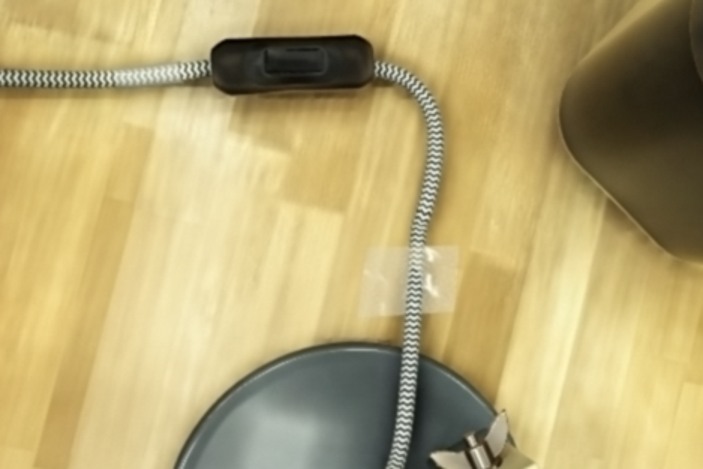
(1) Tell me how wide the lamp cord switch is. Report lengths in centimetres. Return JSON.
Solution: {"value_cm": 2.1}
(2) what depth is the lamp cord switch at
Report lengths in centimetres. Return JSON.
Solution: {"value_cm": 36.1}
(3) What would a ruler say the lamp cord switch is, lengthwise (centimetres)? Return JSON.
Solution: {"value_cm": 6.3}
